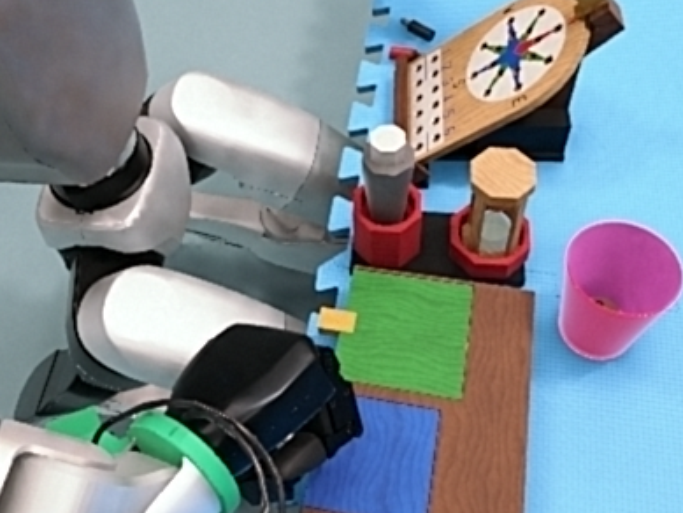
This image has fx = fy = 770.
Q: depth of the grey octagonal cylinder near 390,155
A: I'd say 52.3 cm.
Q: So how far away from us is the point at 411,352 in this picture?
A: The point at 411,352 sits about 55.0 cm away.
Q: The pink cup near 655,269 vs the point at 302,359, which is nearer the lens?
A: That's the point at 302,359.
